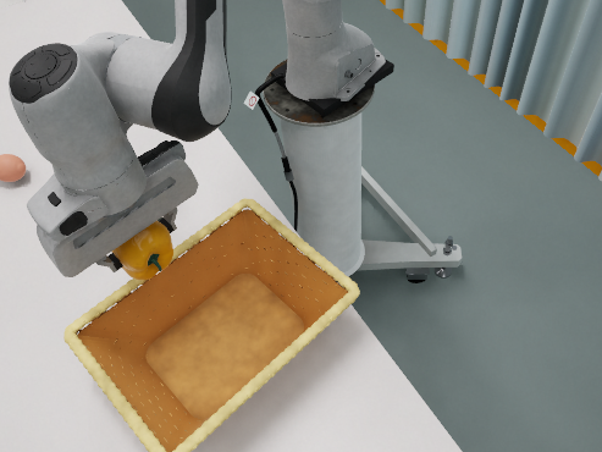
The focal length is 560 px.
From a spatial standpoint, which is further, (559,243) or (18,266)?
(559,243)

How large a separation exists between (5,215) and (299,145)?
58.6cm

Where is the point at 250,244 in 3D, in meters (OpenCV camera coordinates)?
(-0.079, 0.030, 0.899)

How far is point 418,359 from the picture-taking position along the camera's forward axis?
158.4 centimetres

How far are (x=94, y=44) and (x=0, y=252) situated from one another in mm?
543

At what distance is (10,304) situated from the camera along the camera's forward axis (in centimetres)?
91.6

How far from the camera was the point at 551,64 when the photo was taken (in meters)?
1.944

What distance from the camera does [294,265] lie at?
84.1 cm

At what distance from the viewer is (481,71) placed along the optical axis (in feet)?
7.527

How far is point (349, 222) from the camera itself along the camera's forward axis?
147.0 cm

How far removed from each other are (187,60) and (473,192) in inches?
60.64

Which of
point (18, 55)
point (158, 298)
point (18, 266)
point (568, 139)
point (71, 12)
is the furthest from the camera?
point (568, 139)

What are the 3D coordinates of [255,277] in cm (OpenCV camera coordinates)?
(-7.1, 8.3, 90.3)

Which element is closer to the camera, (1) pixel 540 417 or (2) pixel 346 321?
(2) pixel 346 321

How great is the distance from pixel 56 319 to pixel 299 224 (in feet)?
2.405

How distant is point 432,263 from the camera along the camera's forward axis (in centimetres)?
166.3

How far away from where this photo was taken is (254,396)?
790mm
